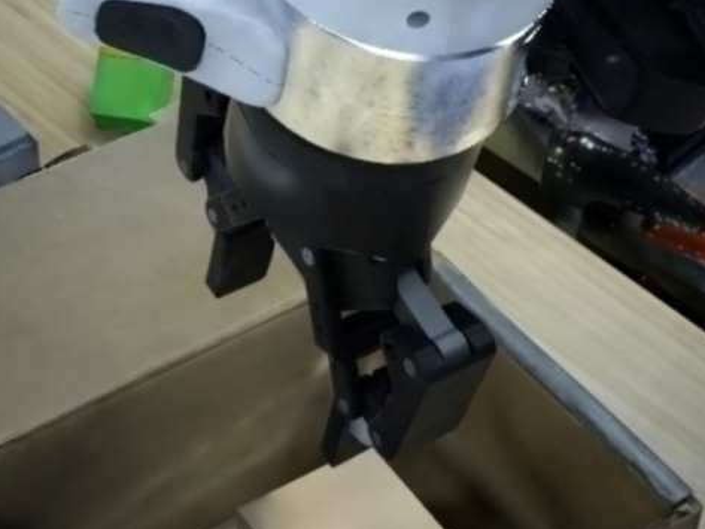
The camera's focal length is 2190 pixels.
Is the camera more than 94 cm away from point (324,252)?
nope
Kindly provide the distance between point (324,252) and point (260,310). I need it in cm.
14.8
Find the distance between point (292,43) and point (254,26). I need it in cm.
1.1
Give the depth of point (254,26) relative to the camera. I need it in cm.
56.8
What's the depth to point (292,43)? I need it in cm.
56.7
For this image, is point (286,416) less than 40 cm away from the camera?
nope
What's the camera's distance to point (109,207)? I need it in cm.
86.5
